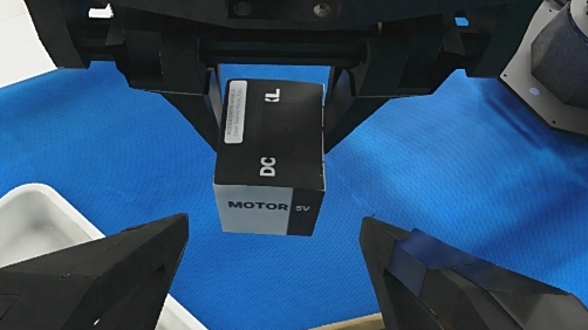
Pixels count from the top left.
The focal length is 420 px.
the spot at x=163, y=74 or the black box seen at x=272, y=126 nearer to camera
The spot at x=163, y=74.

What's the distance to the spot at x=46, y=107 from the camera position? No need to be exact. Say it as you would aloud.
Fifty-one centimetres.

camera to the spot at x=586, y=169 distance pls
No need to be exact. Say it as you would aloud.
Fifty-two centimetres.

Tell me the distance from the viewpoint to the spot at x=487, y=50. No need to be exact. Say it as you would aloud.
Fourteen centimetres.

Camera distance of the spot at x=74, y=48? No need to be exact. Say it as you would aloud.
Thirteen centimetres.

